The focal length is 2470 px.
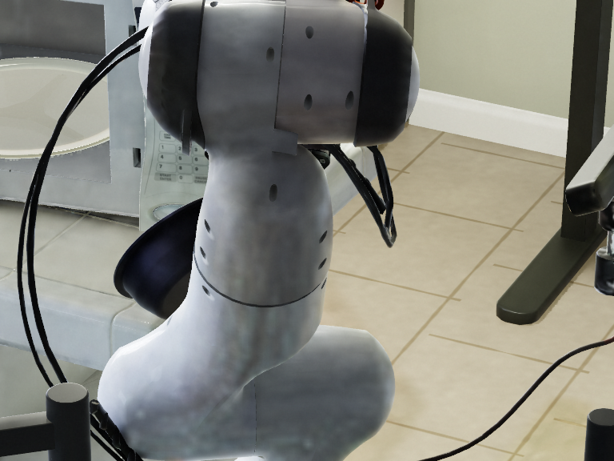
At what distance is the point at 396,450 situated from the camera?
4.14m

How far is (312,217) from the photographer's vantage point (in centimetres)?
190.7

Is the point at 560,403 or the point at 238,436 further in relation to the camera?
the point at 560,403

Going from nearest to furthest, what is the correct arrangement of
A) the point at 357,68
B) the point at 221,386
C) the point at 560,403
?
1. the point at 357,68
2. the point at 221,386
3. the point at 560,403

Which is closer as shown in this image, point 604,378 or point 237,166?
point 237,166

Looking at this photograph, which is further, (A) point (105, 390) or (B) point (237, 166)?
(A) point (105, 390)

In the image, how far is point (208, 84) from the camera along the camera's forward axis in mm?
1896

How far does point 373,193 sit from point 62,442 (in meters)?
0.60

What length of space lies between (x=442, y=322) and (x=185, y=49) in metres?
2.68

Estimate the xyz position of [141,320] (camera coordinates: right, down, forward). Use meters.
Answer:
(-0.175, 0.095, 2.621)

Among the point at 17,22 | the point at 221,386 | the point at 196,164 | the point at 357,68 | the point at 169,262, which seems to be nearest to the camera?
the point at 357,68

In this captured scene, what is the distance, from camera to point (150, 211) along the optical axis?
9.065 feet

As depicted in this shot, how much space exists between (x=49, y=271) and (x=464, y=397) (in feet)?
5.54

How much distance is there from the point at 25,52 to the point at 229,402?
1.18 meters

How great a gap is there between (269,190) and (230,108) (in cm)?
7.0

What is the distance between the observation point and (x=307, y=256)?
192.8 centimetres

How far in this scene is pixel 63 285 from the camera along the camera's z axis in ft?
8.86

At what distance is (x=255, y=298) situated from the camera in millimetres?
1947

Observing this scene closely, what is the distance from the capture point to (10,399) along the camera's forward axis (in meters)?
2.98

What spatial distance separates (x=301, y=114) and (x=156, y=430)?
332 mm

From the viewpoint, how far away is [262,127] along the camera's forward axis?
1.91 meters

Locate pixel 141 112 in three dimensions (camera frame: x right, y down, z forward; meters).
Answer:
(-0.184, -0.131, 2.751)

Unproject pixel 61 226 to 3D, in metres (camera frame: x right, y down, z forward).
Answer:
(-0.280, -0.004, 2.825)
